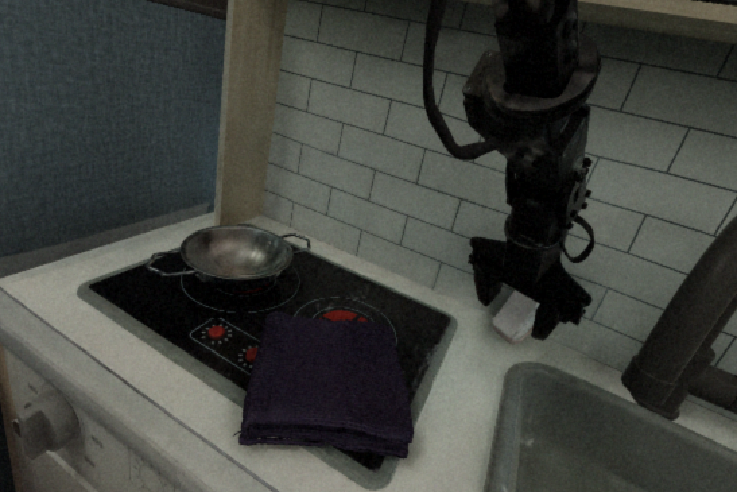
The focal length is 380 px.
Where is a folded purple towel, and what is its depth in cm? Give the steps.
Pixel: (349, 383)
Edge pixels: (249, 377), (408, 391)
Apparent size = √((408 − 249)² + (391 − 377)²) = 160 px
Real size ≈ 10.3 cm
Distance = focal length × real size / apparent size = 380 × 10.3 / 160 = 24.5 cm
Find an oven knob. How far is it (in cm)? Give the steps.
Pixel: (41, 432)
Edge pixels: (32, 399), (59, 449)
Apparent size = √((59 − 32)² + (449 − 399)²) = 57 px
Real size ≈ 3.9 cm
Distance = focal length × real size / apparent size = 380 × 3.9 / 57 = 26.0 cm
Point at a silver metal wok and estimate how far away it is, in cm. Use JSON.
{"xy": [233, 248], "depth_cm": 38.8}
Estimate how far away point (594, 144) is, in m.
0.324
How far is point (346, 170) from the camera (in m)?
0.434
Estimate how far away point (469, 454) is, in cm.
24.6
